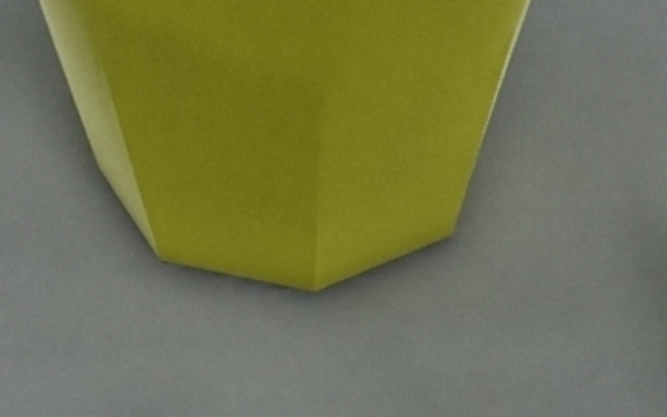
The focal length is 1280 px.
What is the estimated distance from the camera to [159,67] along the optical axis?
0.113m

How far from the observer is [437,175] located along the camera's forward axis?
130mm

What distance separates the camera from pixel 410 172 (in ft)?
0.416

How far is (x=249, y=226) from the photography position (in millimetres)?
129

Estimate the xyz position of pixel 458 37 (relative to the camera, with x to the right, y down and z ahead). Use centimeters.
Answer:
(1.1, -1.5, 11.4)

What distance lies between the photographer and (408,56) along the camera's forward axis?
11.2 cm

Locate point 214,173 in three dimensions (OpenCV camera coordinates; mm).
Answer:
(-11, -3, 123)

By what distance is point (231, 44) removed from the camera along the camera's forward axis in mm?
108

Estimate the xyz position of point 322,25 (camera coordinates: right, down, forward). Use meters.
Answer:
(-0.001, -0.015, 0.105)

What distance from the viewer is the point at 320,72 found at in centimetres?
10.9

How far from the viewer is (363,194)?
0.126 m

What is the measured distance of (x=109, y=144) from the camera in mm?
132

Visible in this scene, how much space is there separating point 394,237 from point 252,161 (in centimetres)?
2.2
